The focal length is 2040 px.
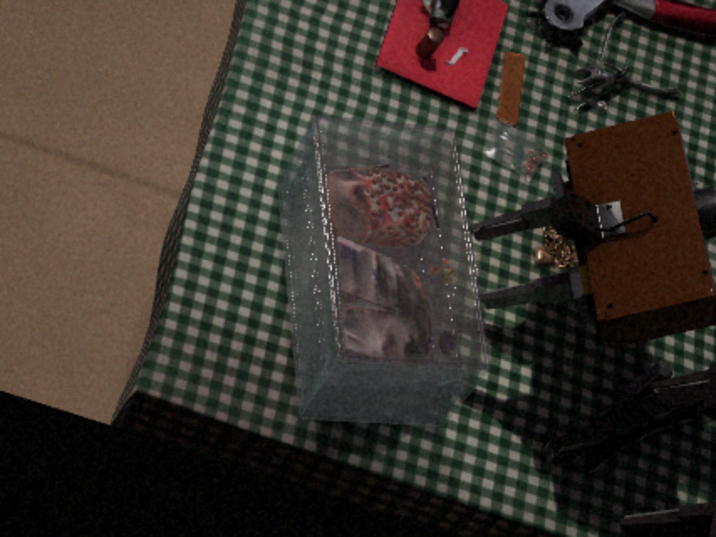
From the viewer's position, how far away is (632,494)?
150.8 cm

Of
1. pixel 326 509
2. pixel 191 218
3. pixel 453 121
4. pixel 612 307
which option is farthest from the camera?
pixel 453 121

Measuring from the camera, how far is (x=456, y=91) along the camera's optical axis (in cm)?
164.2

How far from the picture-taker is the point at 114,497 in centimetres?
108.5

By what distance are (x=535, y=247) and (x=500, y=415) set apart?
0.510 ft

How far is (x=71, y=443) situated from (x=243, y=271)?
0.421 m

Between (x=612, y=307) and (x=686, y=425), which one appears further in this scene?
(x=686, y=425)

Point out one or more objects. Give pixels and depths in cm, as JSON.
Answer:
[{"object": "orange strip", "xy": [508, 93], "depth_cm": 166.5}, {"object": "red handled hole punch pliers", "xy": [690, 14], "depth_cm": 175.2}, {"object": "small clear plastic bag", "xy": [503, 136], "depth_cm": 163.5}, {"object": "brown cylinder", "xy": [421, 51], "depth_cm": 164.1}, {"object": "clear plastic box", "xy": [411, 235], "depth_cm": 144.5}]

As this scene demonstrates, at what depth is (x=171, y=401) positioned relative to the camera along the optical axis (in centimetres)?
142.3

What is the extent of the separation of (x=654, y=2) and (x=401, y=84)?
0.260 m

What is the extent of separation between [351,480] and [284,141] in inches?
10.93

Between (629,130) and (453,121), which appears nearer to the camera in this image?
(629,130)

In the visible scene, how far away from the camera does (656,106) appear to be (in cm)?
171.3

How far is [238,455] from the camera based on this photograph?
1460mm

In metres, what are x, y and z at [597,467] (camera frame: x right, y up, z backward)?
(0.177, -0.147, -1.506)

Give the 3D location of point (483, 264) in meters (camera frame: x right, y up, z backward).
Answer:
(0.097, 0.003, -1.571)

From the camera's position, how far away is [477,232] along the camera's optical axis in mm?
1492

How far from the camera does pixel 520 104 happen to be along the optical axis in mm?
1665
